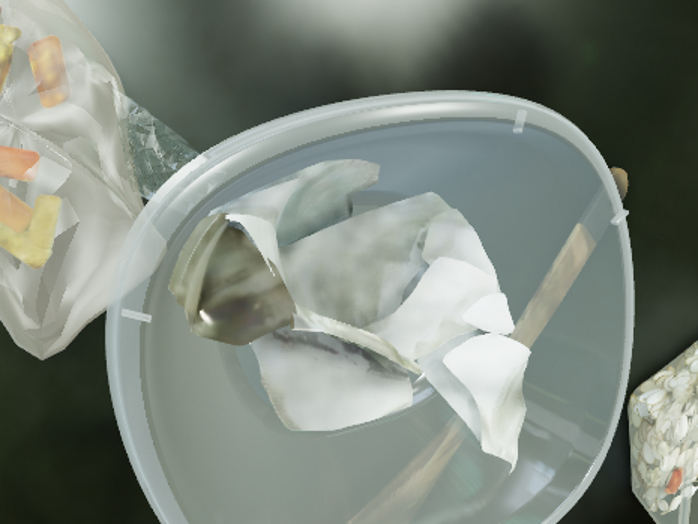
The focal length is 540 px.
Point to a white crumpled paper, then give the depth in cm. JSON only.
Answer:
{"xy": [412, 299], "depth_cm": 19.2}

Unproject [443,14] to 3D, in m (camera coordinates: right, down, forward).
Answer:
(0.043, -0.114, 0.225)

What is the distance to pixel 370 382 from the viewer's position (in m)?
0.204

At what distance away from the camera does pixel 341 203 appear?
20.5 centimetres

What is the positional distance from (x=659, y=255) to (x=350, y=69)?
0.218 m

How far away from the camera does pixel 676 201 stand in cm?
29.4

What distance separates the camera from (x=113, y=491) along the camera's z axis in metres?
0.203

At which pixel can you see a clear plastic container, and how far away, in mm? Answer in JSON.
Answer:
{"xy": [668, 463], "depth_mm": 260}

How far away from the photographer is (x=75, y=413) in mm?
194

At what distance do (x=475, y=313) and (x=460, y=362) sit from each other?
1.9 cm

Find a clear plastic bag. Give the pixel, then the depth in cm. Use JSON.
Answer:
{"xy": [54, 182], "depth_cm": 15.5}

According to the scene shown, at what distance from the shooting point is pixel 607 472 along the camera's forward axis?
31.1 cm

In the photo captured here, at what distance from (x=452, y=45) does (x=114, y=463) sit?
23.6 cm

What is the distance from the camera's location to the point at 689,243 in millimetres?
305

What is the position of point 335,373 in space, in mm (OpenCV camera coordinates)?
(-5, 41, 197)

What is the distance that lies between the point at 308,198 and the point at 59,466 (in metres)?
0.153

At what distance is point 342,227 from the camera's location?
199 mm
